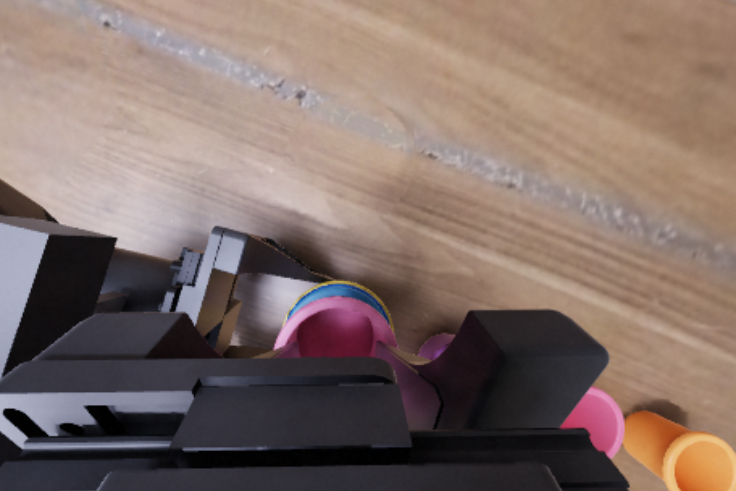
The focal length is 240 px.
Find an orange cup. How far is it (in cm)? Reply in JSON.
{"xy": [670, 444], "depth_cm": 19.4}
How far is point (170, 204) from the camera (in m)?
0.232
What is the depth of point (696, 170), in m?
0.239
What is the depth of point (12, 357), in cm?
6.6
